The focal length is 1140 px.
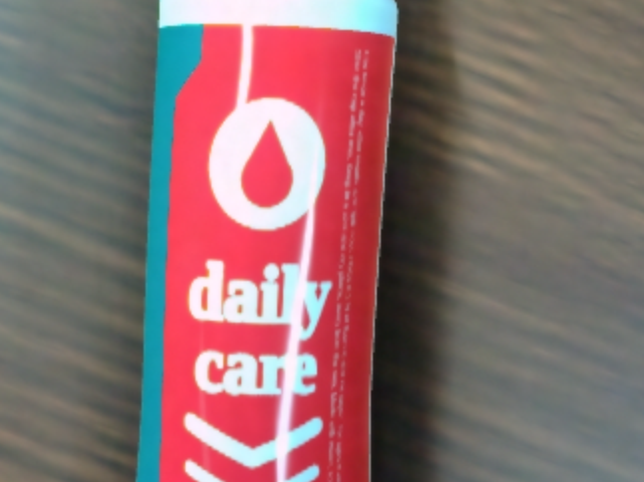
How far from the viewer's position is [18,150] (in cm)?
11.3

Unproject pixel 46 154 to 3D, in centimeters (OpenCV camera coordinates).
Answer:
(-2.8, -0.9, 11.3)

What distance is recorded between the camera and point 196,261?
0.309ft

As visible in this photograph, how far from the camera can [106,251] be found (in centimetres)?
11.4

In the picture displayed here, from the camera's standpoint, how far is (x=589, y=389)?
0.382 feet

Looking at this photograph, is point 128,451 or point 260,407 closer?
point 260,407

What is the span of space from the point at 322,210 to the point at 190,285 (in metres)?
0.01

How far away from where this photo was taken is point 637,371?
0.12m

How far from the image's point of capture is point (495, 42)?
113 millimetres

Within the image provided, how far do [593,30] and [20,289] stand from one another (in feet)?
0.20

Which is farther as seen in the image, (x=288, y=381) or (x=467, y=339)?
(x=467, y=339)

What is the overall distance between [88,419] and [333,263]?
36 mm

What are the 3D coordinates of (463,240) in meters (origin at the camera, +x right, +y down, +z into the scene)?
(0.014, 0.000, 0.115)

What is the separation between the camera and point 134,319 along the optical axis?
0.377 feet

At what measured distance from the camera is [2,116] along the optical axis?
113 millimetres

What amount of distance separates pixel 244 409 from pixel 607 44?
51 millimetres

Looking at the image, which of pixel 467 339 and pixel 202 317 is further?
pixel 467 339

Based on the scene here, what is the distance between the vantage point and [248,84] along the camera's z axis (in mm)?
92

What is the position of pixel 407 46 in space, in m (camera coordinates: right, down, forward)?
(0.008, -0.019, 0.113)

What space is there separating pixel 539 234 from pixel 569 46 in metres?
0.02

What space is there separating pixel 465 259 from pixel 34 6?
50mm
